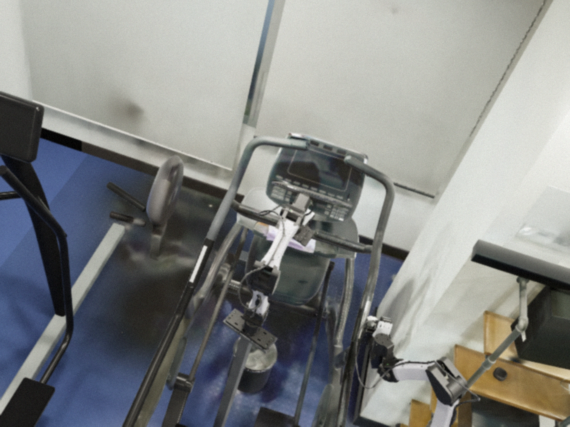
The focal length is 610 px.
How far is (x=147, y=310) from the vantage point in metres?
3.541

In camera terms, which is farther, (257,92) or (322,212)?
(257,92)

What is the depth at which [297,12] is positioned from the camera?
312.1 centimetres

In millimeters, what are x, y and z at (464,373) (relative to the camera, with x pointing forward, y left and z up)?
(2570, -764, -679)

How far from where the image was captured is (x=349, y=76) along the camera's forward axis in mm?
3302

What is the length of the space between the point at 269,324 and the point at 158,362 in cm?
149.3

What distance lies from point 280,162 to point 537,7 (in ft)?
4.732

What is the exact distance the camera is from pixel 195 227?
13.303 ft

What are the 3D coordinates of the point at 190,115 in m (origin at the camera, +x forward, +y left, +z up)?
(3.766, 0.588, 0.612)

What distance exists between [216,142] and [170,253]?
0.768m

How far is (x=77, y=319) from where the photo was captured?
11.177 ft

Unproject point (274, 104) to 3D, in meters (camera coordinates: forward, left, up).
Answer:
(3.540, 0.063, 0.640)

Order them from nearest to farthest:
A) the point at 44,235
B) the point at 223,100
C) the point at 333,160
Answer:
the point at 333,160, the point at 44,235, the point at 223,100

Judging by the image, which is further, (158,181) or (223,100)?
(223,100)

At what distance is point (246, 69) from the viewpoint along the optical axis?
3.446 metres

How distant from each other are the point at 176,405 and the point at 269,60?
1.920 meters

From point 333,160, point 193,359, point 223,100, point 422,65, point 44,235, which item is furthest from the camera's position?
point 223,100

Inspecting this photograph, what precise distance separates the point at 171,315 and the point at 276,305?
691 mm

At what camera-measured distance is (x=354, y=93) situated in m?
3.364

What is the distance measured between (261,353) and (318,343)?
40.5 cm

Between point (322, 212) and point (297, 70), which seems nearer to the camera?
point (322, 212)

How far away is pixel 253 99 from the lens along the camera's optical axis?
11.974 feet

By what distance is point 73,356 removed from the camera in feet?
10.663
